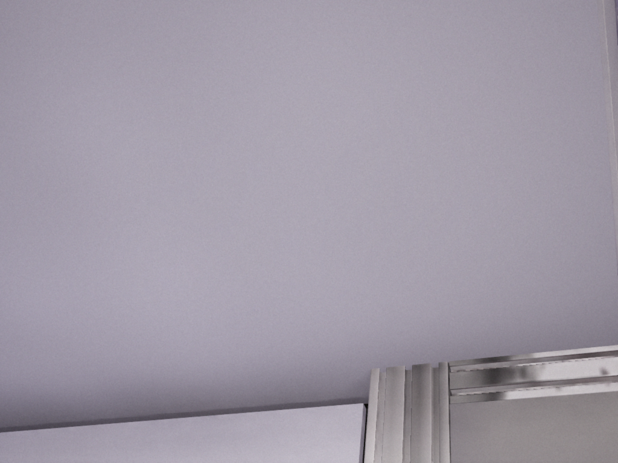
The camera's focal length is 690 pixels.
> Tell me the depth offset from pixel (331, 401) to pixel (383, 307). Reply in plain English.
-138 millimetres.
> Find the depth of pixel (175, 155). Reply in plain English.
About 612 millimetres.
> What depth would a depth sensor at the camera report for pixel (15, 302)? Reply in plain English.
Approximately 796 millimetres.
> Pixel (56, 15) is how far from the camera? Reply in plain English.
Roughly 529 millimetres.
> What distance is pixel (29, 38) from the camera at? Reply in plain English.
546 millimetres or so.
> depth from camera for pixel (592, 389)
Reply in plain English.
It's roughly 690 millimetres from the lens.
